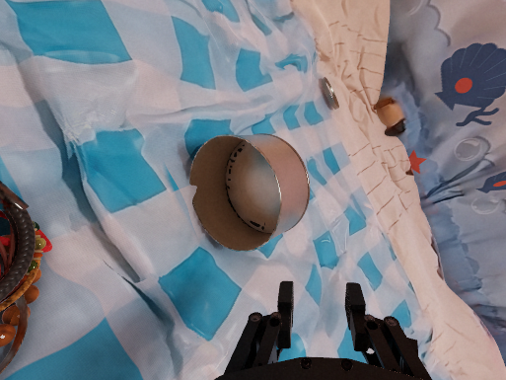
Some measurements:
In this image, the metal tin located at column 248, row 173 sits on the gripper's left.
In this image, pixel column 351, row 258 sits on the gripper's right.
In this image, pixel column 124, row 13 sits on the gripper's left.
